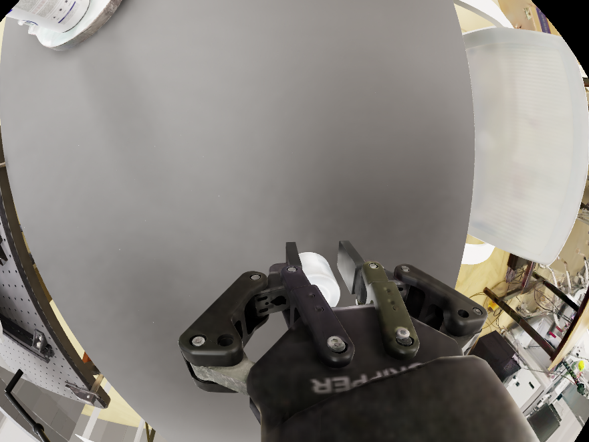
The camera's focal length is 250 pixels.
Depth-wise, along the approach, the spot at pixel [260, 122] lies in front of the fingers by 9.9 cm.
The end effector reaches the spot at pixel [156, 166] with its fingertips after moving 15.4 cm to the left, 5.7 cm up and 9.8 cm forward.
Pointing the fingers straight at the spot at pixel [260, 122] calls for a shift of 4.1 cm to the left and 9.6 cm up.
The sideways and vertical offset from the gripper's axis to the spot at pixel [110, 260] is 24.6 cm to the left and 5.5 cm down.
